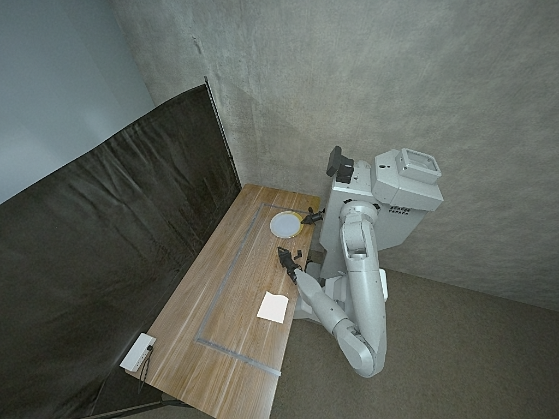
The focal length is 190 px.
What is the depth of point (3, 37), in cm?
83.6
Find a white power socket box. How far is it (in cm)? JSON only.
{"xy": [134, 361], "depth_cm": 90.4}
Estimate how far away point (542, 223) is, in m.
1.299
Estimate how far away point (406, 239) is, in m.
1.761
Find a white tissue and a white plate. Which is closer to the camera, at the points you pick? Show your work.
White tissue: pixel (276, 303), depth ≈ 110.9 cm
White plate: pixel (284, 222), depth ≈ 151.7 cm
Comparison: 110.9 < 151.7
Answer: white tissue
